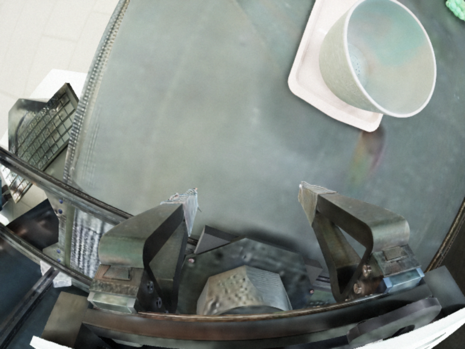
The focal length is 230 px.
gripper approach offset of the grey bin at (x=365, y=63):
0.18 m
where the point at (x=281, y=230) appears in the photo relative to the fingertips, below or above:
below
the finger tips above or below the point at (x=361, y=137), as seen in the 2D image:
below
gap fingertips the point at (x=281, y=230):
0.20 m
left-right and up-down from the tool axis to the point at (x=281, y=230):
0.06 m right and 0.15 m down
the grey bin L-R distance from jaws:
0.17 m right
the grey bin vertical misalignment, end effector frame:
0.08 m up
